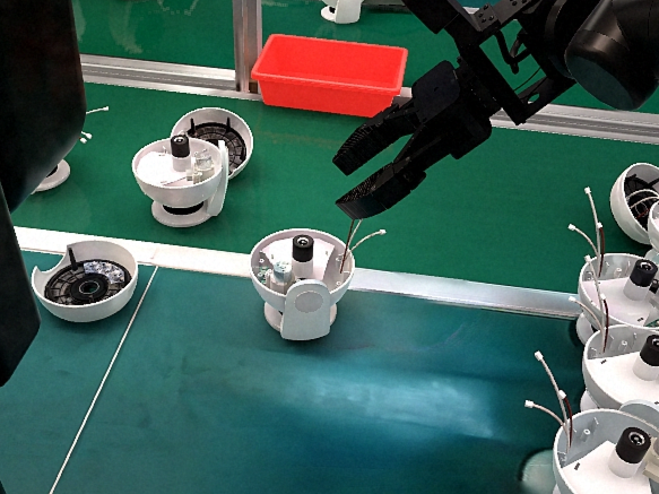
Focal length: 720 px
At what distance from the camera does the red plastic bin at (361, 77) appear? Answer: 134.1 centimeters
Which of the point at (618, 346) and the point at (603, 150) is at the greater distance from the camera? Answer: the point at (603, 150)
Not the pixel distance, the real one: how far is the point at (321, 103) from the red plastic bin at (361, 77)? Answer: 14.7 centimeters
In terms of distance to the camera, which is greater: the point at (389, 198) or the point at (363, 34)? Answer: the point at (363, 34)
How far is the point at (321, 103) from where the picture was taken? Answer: 123.4 centimeters
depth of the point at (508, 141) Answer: 120.0 centimeters
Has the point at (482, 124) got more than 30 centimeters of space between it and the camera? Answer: yes
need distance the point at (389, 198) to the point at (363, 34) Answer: 92.6 centimeters
